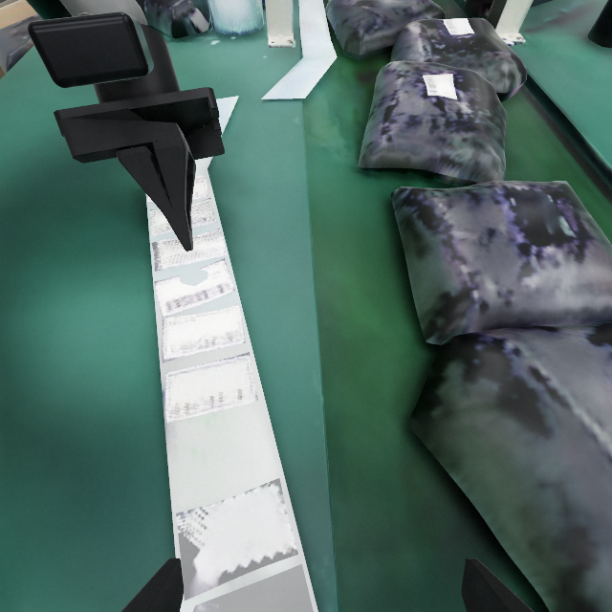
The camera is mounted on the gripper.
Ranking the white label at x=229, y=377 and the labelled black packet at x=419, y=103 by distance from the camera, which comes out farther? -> The labelled black packet.
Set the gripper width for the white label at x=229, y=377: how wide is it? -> Around 33 millimeters.
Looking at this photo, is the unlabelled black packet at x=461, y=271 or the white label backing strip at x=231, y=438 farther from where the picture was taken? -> The unlabelled black packet.
